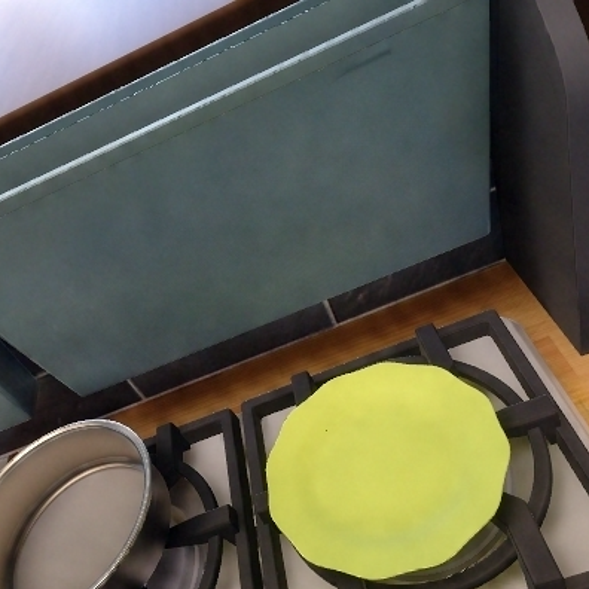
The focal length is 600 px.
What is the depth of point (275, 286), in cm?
29.1
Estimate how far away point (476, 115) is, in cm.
24.1
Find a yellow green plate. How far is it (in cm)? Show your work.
Position in the image: (441, 458)
Edges: (299, 553), (473, 388)
Apparent span = √((473 − 299)² + (553 − 388)²) = 240 px
Real span ≈ 9.5 cm
Distance = focal length × real span / apparent span = 600 × 9.5 / 240 = 23.8 cm
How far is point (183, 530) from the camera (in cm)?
26.5
